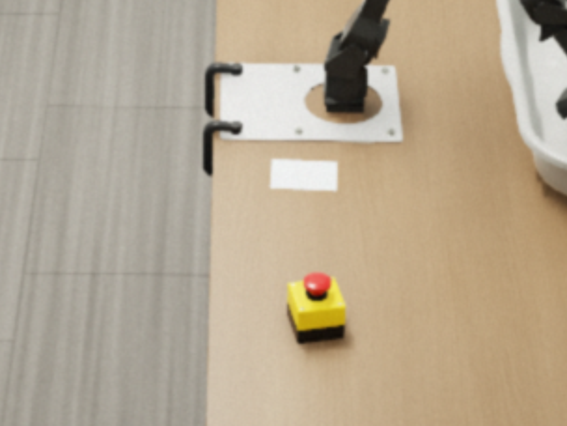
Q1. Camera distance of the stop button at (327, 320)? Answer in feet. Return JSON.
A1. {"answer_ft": 9.3}

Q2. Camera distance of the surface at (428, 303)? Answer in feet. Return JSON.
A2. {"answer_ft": 9.6}

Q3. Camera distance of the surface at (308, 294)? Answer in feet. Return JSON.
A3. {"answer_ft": 9.3}

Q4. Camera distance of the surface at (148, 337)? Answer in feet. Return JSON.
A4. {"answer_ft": 13.1}

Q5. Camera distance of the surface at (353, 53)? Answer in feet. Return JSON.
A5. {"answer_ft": 10.6}

